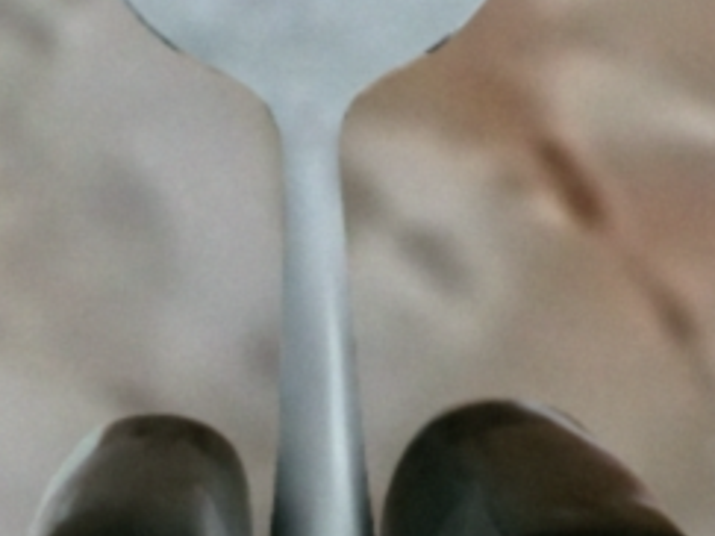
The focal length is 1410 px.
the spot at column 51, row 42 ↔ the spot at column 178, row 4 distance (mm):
66
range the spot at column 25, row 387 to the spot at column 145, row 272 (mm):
21
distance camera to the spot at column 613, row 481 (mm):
86
